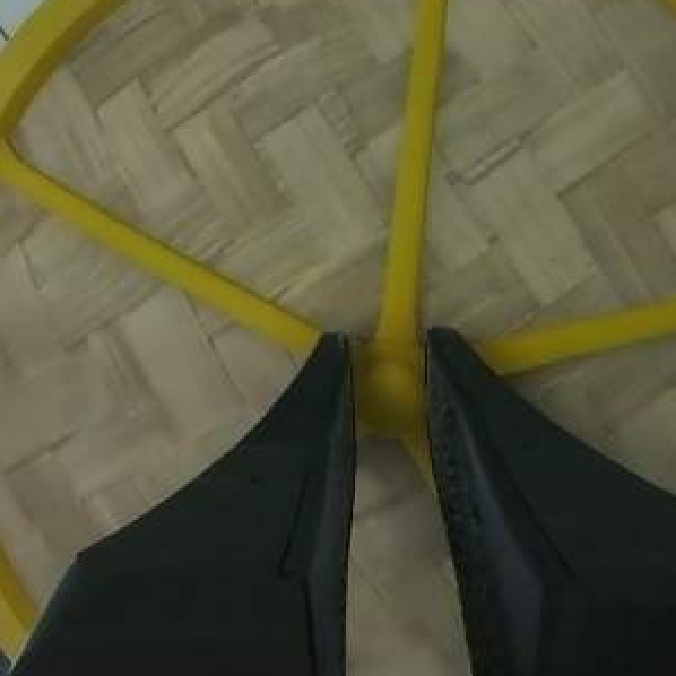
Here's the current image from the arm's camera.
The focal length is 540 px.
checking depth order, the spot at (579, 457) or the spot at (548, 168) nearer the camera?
The spot at (579, 457).
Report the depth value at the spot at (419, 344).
4.8 inches.
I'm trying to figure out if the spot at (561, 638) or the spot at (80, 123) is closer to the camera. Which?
The spot at (561, 638).
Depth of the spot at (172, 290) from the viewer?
5.1 inches.
